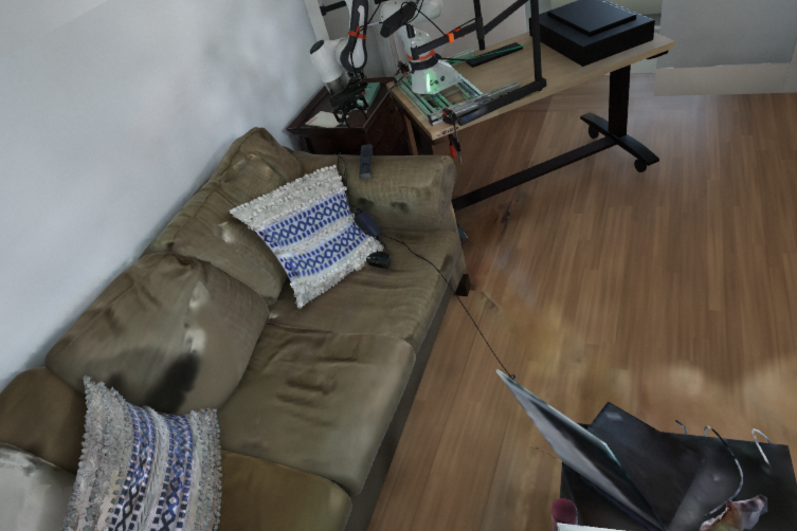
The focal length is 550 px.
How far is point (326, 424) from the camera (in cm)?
164.9
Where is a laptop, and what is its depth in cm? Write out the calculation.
Pixel: (636, 465)
Edges: (518, 402), (684, 499)
Span in pixels = √((684 − 518)² + (499 − 402)²) = 192 px
True span ≈ 45.2 cm
Depth = focal length × true span ÷ span in pixels = 550 × 45.2 ÷ 192 = 129.5 cm
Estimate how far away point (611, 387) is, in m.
2.097
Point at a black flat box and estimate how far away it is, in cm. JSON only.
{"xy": [596, 11], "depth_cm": 254.5}
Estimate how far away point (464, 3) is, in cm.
354.5
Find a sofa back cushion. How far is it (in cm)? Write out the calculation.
Pixel: (164, 315)
Edges: (96, 298), (238, 383)
Span in pixels = √((238 − 96)² + (383 − 298)²) = 165 px
True span ≈ 50.4 cm
Depth = focal length × true span ÷ span in pixels = 550 × 50.4 ÷ 165 = 168.0 cm
